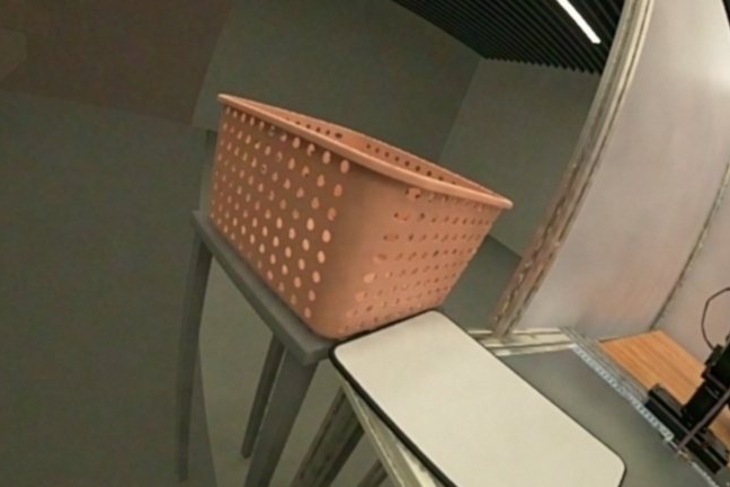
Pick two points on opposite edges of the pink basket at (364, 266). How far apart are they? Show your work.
True size ≈ 33.4 cm
Opposite edges: (211, 179), (455, 283)
Apparent size = √((455 − 211)² + (283 − 179)²) = 265 px
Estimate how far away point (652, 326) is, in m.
0.992
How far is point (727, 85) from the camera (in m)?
0.569
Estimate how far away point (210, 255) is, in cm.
48.6
